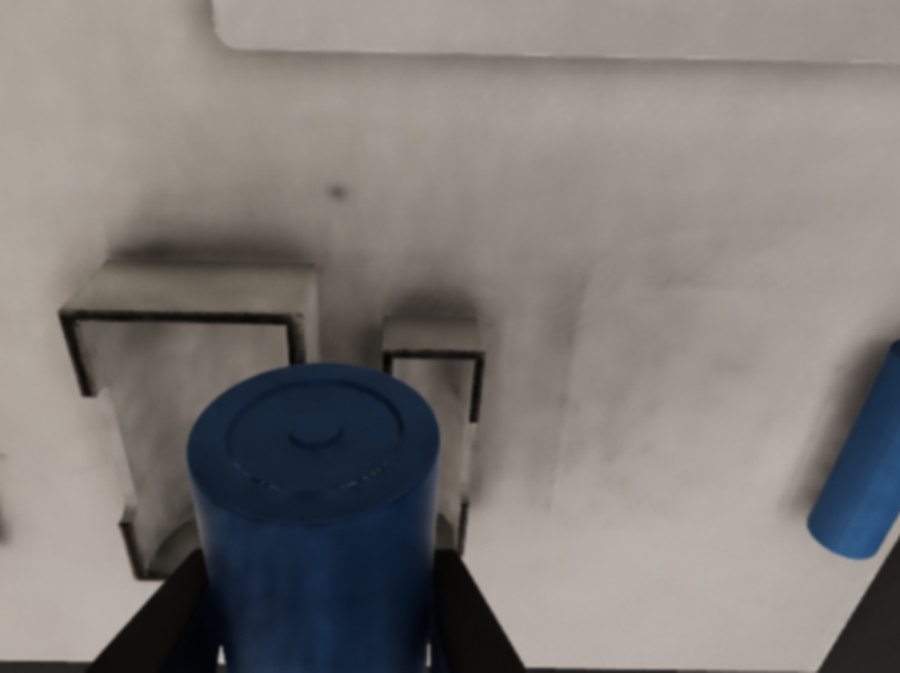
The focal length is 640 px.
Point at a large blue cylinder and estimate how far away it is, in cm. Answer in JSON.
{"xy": [304, 542], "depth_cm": 6.9}
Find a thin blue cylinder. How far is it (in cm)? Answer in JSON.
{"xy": [873, 463], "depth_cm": 13.0}
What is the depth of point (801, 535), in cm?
15.7
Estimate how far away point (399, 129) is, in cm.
10.8
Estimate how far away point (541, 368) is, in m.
0.13
